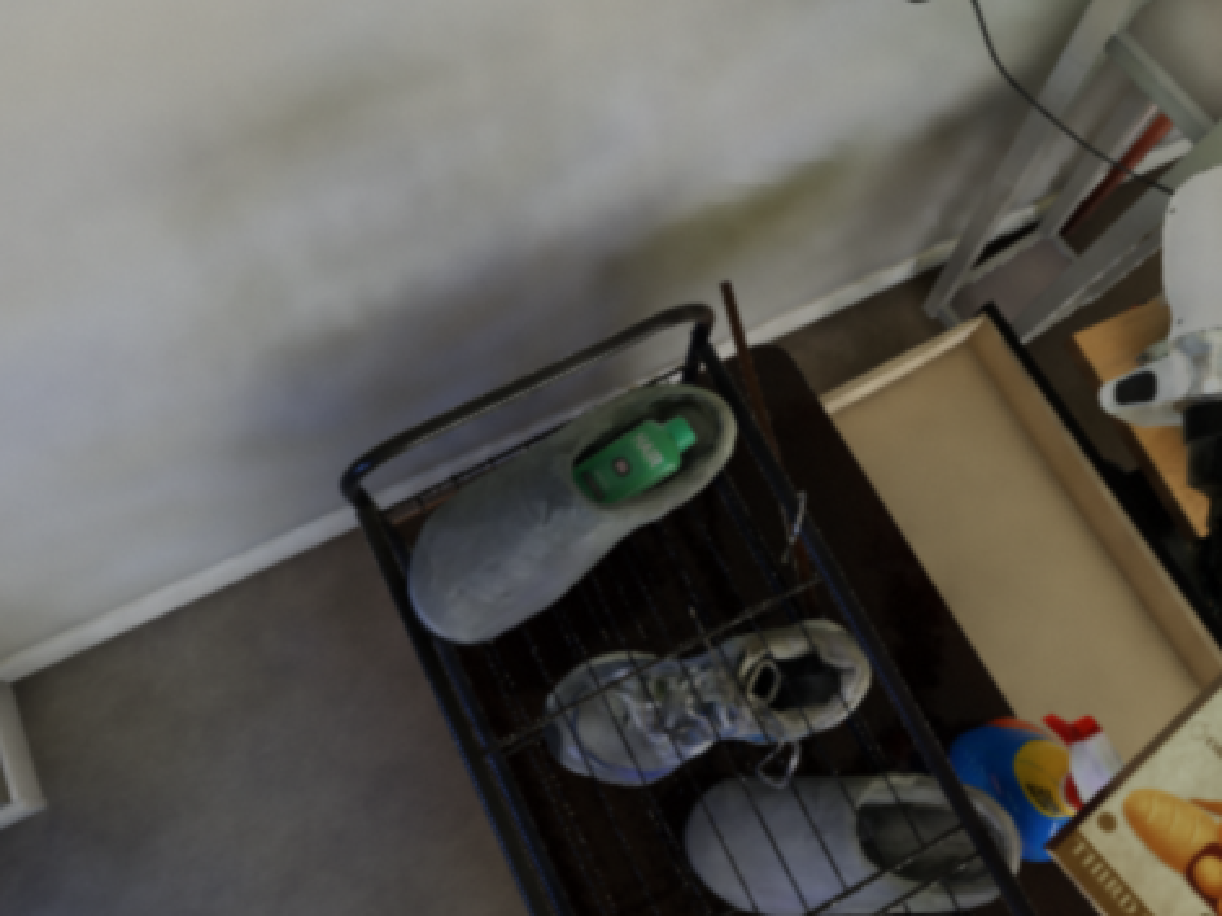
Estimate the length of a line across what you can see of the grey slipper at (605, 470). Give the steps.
True size ≈ 26.7 cm
Endpoints: (412, 616), (712, 391)
Size in the image = sqrt((712 - 412)^2 + (616 - 391)^2) = 375 px
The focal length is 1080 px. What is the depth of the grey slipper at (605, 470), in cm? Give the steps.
Depth = focal length * true size / size in the image = 1080 * 26.7 / 375 = 76.9 cm
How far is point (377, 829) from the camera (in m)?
1.727
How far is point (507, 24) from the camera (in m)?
0.890
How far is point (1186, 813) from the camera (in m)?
0.672
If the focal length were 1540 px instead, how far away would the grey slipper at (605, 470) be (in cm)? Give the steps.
Depth = focal length * true size / size in the image = 1540 * 26.7 / 375 = 109.6 cm
